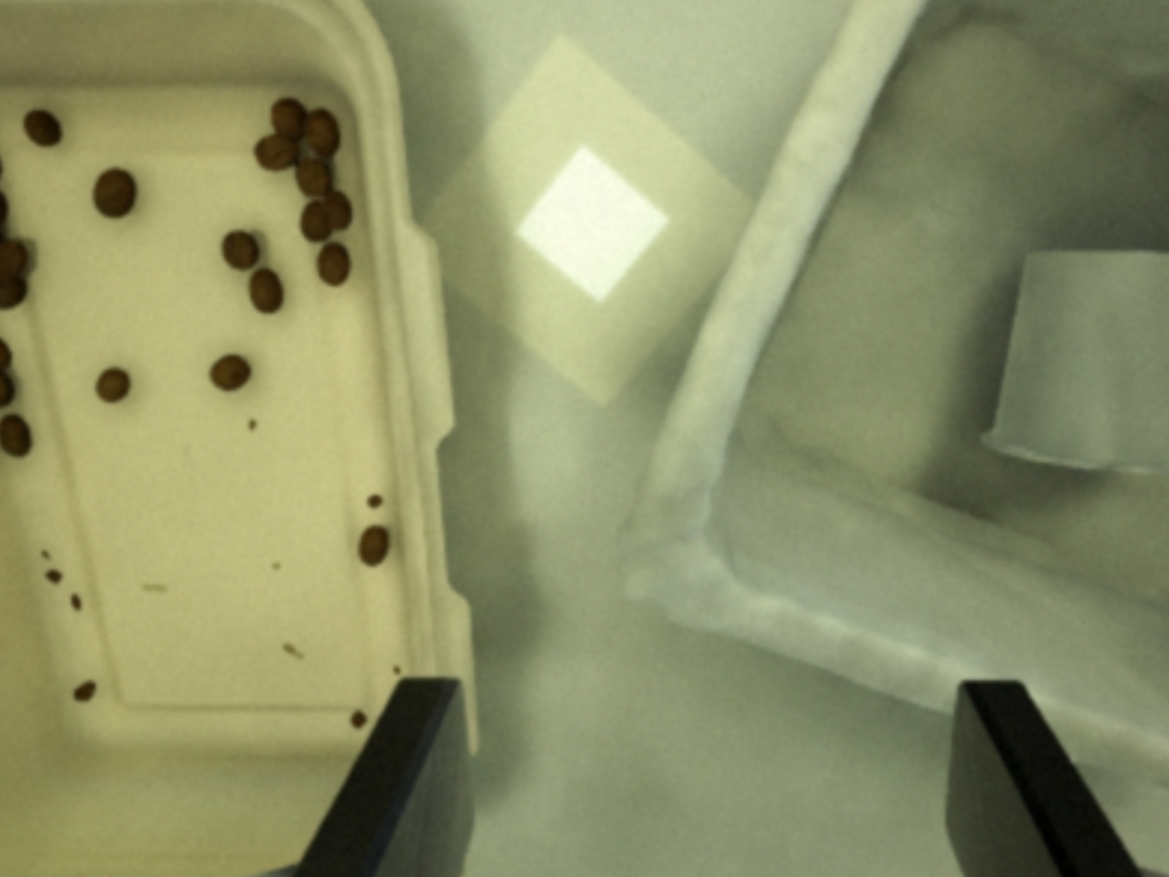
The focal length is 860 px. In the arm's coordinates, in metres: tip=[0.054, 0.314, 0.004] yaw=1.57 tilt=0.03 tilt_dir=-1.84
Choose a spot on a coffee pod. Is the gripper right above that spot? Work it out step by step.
Coffee pod: at (1084, 332)
Spot straight below the gripper: (712, 557)
Gap right in the picture ≈ 0.077 m
Gap up in the picture ≈ 0.030 m
Picture right, in the arm's axes = (cos(yaw), sin(yaw)) = (cos(1.57), sin(1.57)) = (0.001, 1.000)
Picture up, in the arm's axes = (-sin(yaw), cos(yaw)) = (-1.000, 0.001)
Move = gap right × picture right + gap up × picture up = 0.077 × (0.001, 1.000) + 0.030 × (-1.000, 0.001) = (-0.030, 0.077) m
New position = tip + move = (0.054, 0.314) + (-0.030, 0.077) = (0.024, 0.391) m
Length of the move = √((-0.030)² + 0.077²) = 0.083 m
Lined up (within 0.02 m)? 0.083 ≥ 0.02, so no
